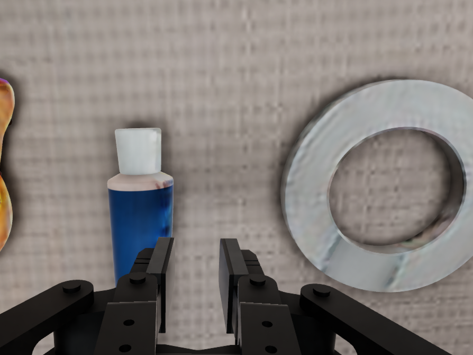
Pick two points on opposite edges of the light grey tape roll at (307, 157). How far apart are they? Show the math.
Physical size ~ 12.7 cm
Edge pixels: (380, 81), (380, 291)
Size in the image = 291 - 81 = 210 px
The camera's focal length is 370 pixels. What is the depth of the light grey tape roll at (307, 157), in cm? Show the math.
Depth = focal length * physical size / size in the image = 370 * 12.7 / 210 = 22.4 cm
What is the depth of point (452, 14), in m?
0.207
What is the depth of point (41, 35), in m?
0.203
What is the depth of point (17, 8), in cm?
19.9
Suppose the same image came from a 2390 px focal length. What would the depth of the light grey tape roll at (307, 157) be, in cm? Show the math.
Depth = focal length * physical size / size in the image = 2390 * 12.7 / 210 = 144.5 cm
